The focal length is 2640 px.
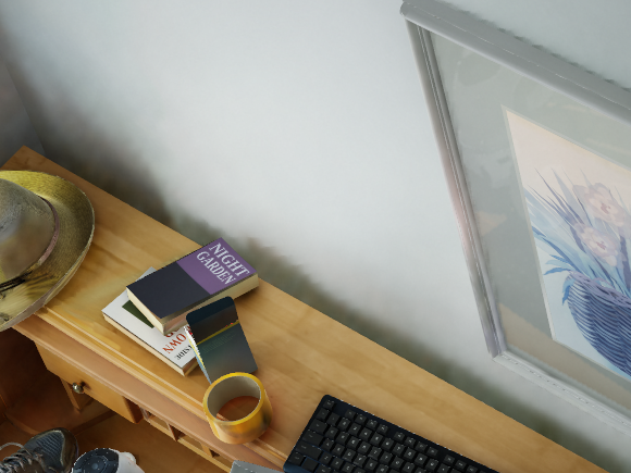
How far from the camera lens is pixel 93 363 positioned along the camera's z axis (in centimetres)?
397.2

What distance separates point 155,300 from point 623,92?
3.804ft

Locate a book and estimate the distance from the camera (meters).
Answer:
(132, 318), 3.912 meters

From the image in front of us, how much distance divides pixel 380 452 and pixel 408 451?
40 mm

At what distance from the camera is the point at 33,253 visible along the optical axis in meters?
3.997

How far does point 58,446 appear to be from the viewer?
4.285 m

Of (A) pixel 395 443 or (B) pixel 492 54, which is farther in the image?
(A) pixel 395 443

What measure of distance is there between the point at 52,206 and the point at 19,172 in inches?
4.68

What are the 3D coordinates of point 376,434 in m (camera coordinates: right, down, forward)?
(0.086, 0.276, 3.678)

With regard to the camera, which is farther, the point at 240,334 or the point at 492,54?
the point at 240,334

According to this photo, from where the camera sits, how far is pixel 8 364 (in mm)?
4357

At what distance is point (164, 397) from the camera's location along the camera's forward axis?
389.4cm

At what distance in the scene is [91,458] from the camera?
3698mm

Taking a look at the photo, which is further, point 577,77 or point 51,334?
point 51,334

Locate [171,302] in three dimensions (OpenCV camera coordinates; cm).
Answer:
(-21.2, 9.8, 387.7)

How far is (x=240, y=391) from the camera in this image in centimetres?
379.7

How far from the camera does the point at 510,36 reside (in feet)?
9.850

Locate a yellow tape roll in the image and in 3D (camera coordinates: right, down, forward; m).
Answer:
(249,384), at (-0.094, 0.212, 3.775)
